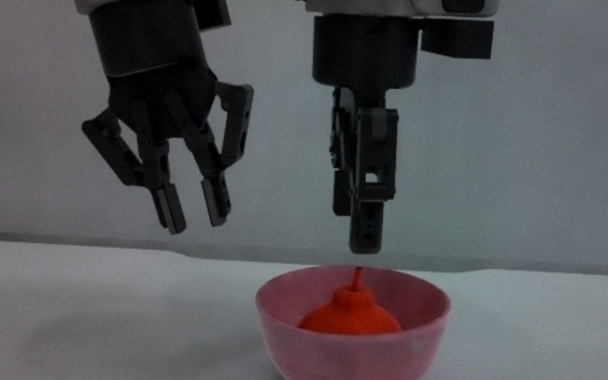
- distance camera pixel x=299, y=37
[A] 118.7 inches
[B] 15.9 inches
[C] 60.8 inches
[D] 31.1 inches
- [D]
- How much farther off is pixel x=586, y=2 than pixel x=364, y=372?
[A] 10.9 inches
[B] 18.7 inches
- [A]
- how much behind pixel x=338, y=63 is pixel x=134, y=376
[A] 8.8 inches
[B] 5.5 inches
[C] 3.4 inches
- [C]
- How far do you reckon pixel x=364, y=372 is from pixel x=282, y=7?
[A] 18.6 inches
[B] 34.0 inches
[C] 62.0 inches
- [A]
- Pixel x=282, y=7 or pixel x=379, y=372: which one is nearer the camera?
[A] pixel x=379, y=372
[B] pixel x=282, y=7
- [A]
